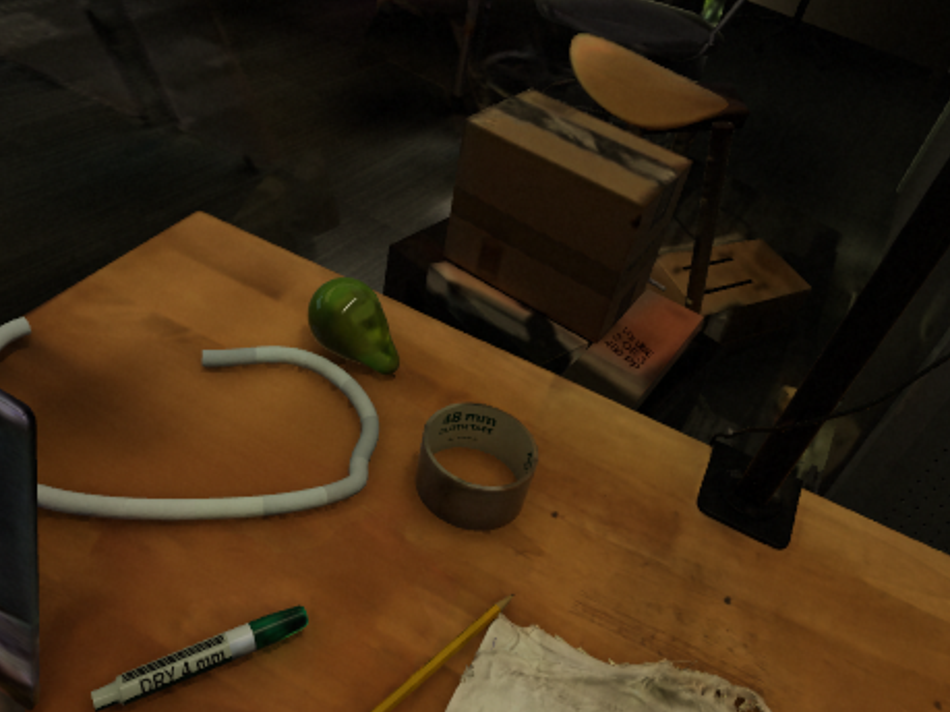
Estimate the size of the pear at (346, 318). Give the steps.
Physical size ≈ 7.4 cm
Edges: (333, 279), (361, 363)
Size in pixels = √((361 - 333)² + (363 - 279)²) = 89 px
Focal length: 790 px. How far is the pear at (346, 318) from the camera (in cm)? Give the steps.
Distance from the camera = focal length · physical size / size in pixels = 790 · 7.4 / 89 = 65.7 cm
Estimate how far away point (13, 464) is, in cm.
33.2
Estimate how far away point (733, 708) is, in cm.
50.7
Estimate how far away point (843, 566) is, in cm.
62.7
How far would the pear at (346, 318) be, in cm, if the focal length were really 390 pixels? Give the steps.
Distance from the camera = focal length · physical size / size in pixels = 390 · 7.4 / 89 = 32.4 cm
